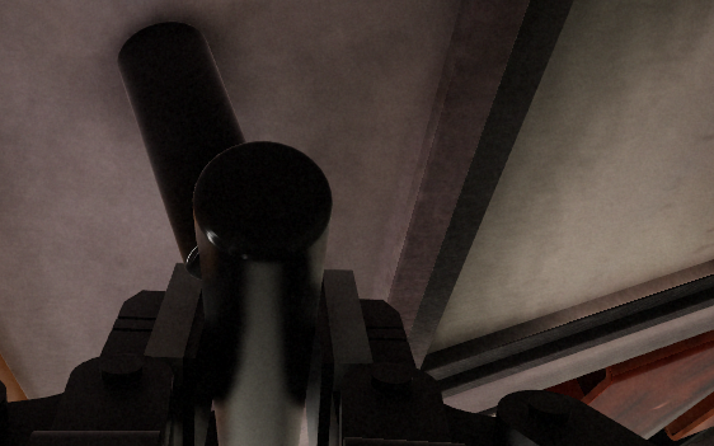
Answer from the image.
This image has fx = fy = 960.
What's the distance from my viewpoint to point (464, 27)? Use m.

0.144 meters.

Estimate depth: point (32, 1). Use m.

0.112 meters.

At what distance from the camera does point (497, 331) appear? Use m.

0.310 meters.

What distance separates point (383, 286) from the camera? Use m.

0.225 meters.

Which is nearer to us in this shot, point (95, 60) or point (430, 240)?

Point (95, 60).

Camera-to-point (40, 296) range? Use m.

0.170 meters.

